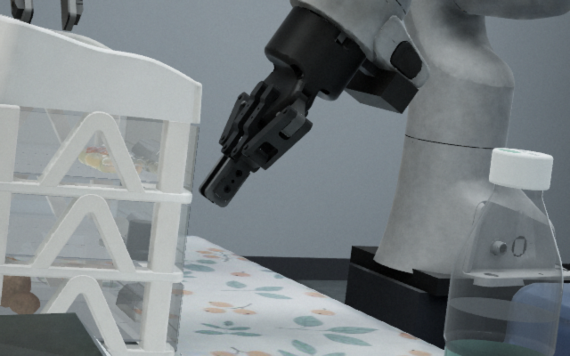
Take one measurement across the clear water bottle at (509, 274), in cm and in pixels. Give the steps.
Real size ≈ 5.9 cm
Edge pixels: (452, 267), (563, 281)
Size in the image = √((563 - 452)² + (281 - 267)²) = 112 px
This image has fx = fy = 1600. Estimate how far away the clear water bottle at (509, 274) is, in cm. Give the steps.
Depth = focal length · real size / size in the image = 1600 · 5.9 / 112 = 84.3 cm
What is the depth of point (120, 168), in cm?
119.1
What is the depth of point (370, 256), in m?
1.755
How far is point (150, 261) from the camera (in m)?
1.217
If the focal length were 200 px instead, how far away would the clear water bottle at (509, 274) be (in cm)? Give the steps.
Depth = focal length · real size / size in the image = 200 · 5.9 / 112 = 10.5 cm
